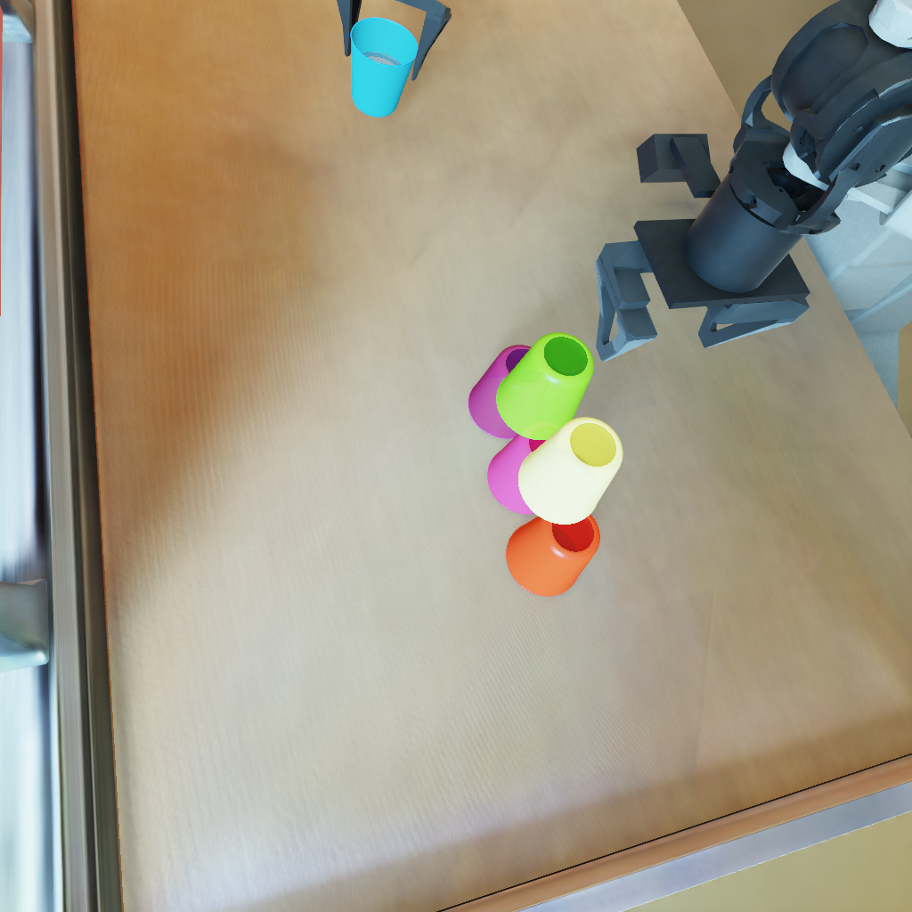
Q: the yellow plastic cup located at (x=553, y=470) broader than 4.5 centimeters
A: yes
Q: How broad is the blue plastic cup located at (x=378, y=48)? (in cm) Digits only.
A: 7.0
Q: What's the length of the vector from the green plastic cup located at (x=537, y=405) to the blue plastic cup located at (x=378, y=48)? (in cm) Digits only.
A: 52.2
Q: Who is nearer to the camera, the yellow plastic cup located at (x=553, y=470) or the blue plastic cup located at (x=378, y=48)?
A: yellow plastic cup
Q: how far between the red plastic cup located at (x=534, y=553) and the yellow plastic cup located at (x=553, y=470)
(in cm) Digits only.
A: 9.9
